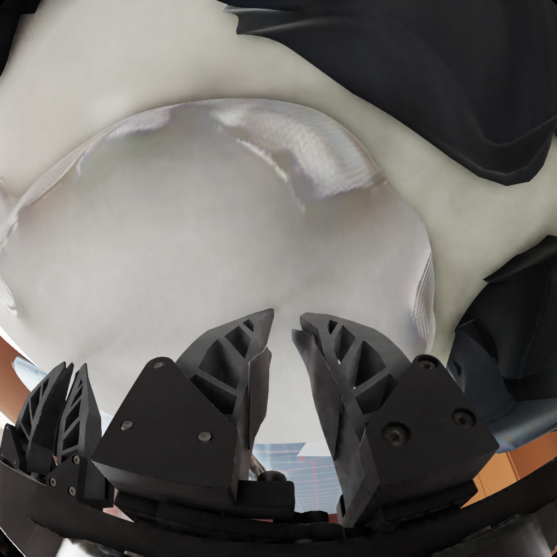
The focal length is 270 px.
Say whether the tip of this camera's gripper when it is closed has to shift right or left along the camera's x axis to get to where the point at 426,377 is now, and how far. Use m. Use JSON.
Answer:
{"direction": "right", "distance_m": 0.030}

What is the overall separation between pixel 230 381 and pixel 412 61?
121 mm

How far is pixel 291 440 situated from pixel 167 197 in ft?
0.734

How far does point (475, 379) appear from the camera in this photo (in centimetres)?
12.3

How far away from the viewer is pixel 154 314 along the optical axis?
0.122m

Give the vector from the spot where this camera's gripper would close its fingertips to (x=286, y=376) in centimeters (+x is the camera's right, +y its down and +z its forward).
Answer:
(0.1, 3.5, 3.1)

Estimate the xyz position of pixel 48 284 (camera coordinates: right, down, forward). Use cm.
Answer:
(-12.8, 0.3, 11.1)

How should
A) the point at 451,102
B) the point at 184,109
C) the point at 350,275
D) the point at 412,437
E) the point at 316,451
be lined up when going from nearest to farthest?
the point at 412,437 < the point at 451,102 < the point at 184,109 < the point at 350,275 < the point at 316,451

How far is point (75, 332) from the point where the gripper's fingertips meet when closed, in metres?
0.134

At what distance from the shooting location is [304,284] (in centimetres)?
11.4

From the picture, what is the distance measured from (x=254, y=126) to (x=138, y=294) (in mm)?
88

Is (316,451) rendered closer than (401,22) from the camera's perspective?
No

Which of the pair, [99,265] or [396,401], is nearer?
[396,401]

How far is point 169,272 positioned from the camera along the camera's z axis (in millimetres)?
106

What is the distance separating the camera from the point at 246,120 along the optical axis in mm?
82

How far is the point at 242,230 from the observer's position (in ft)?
0.315

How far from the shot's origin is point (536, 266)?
3.82 inches

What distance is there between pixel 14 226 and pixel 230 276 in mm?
125

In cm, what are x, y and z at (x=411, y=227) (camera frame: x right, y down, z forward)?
(6.3, -2.4, 11.6)

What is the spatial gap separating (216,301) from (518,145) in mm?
147

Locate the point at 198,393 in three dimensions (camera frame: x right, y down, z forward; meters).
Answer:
(-0.016, 0.023, 0.049)

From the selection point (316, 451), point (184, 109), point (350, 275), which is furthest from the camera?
point (316, 451)

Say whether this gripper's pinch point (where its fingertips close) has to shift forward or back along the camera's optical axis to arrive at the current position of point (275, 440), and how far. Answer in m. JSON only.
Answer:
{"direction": "forward", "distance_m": 0.096}

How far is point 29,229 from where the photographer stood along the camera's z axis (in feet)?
0.303

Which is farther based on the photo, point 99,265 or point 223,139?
point 99,265

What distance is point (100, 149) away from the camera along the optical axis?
0.081 metres

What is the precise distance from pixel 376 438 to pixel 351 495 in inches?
0.85
